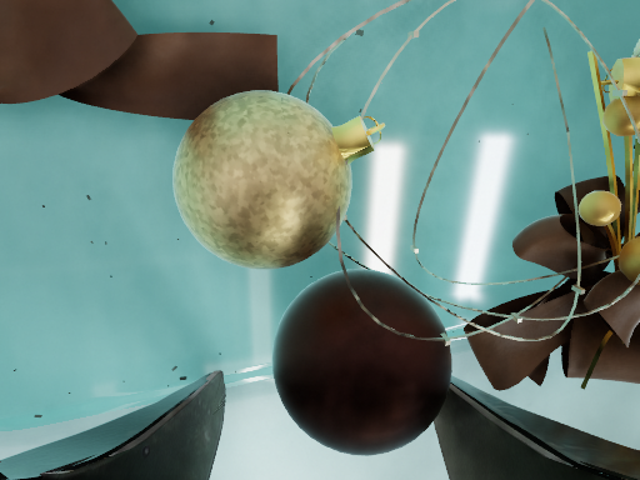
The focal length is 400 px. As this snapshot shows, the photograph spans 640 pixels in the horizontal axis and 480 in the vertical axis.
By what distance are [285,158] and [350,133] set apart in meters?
0.016

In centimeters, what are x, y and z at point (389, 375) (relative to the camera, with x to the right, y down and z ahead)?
(1.5, 3.0, 8.8)

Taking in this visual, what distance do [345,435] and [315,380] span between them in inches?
0.57

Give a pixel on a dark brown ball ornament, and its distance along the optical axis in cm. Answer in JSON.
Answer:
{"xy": [381, 393], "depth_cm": 8.8}

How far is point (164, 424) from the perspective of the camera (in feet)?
0.273

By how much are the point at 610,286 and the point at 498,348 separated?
0.125 ft

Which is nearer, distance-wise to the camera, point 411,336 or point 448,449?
point 411,336

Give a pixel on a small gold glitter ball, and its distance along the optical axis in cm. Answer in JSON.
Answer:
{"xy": [228, 186], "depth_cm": 7.1}

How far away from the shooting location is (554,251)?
0.126 m

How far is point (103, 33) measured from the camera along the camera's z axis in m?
0.078

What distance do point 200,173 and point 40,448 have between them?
0.052 metres

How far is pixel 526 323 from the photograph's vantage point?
0.135 metres

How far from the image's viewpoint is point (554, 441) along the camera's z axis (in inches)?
2.72

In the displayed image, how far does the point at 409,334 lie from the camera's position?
0.303 ft

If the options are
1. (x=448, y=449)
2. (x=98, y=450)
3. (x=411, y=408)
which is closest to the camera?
(x=98, y=450)

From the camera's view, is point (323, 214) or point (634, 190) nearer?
point (323, 214)

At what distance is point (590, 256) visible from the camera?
0.127 metres

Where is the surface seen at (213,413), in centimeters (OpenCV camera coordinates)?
(-3.1, 5.1, 11.8)

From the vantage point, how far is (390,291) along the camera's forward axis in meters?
0.099
